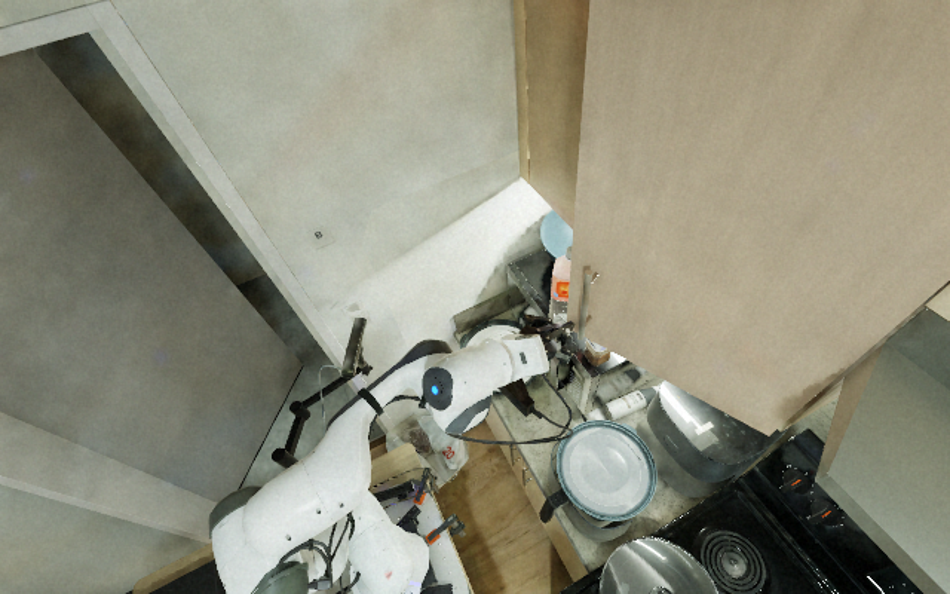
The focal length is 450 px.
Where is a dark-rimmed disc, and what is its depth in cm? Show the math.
Location: (615, 475)
Endpoints: (607, 420), (607, 521)
Apparent span = 521 - 420 = 101 px
Actual span ≈ 25.9 cm
Depth = focal length * actual span / apparent span = 450 * 25.9 / 101 = 115.4 cm
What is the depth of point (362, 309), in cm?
135.6
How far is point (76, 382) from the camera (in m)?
1.45
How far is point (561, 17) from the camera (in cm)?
80.1
